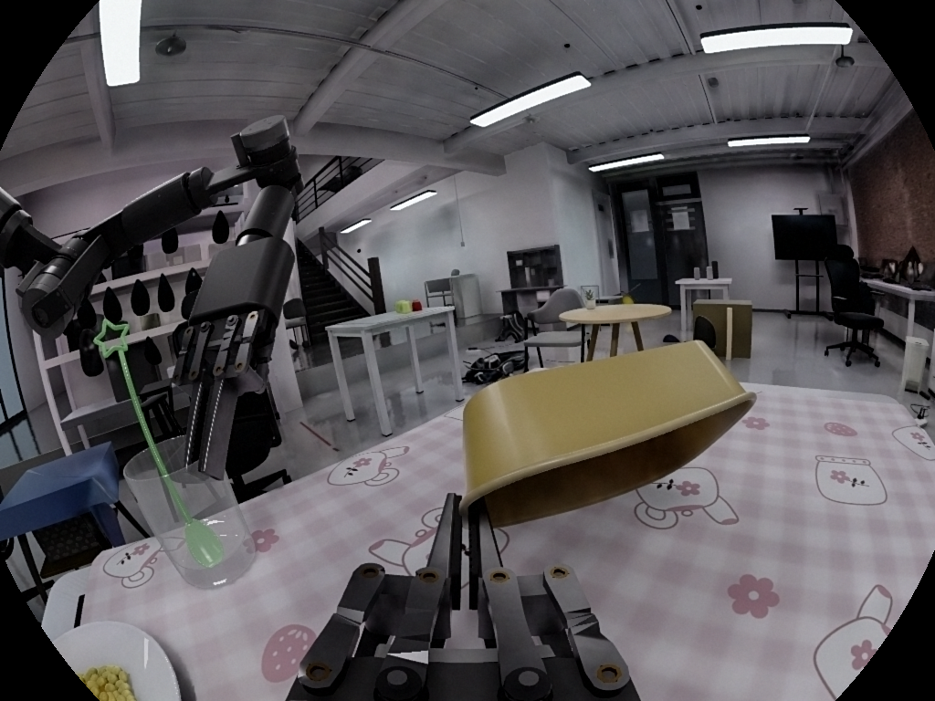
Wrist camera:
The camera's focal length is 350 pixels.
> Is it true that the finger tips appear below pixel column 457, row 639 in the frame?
No
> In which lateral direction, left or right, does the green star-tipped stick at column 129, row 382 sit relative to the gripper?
Left
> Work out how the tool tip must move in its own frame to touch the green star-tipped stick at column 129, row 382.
Left 28.5 cm, then up 5.3 cm, then forward 3.6 cm
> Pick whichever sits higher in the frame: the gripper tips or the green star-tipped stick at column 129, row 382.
The green star-tipped stick at column 129, row 382
